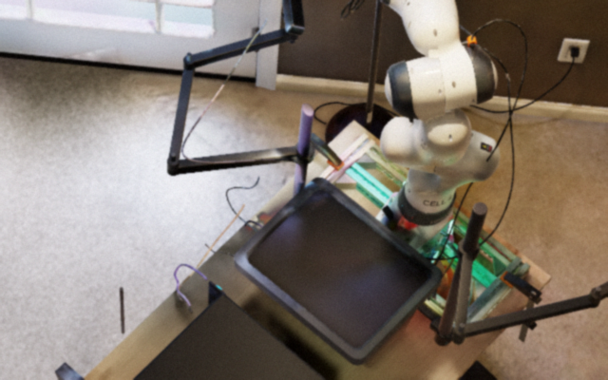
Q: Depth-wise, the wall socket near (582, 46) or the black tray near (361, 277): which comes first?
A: the black tray
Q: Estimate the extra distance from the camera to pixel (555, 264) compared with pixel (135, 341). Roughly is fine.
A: 1.0 metres
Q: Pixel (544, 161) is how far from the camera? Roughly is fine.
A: 5.2 metres
